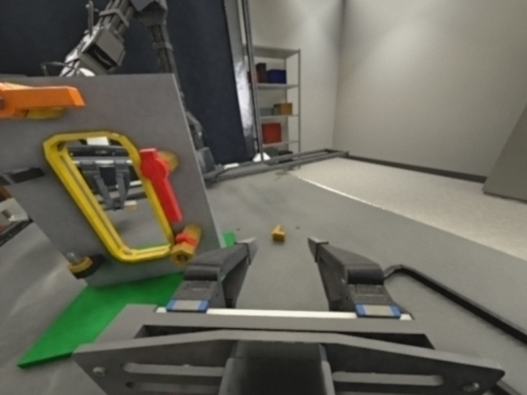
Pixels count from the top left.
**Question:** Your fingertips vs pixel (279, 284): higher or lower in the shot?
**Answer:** higher

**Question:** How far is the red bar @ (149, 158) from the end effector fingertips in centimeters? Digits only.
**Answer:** 13.5

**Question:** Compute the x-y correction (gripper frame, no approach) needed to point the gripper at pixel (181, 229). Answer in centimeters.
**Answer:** left: 13.0 / down: 2.0

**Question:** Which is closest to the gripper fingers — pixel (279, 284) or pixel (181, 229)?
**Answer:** pixel (279, 284)

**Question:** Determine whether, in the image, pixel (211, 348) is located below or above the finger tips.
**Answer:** below

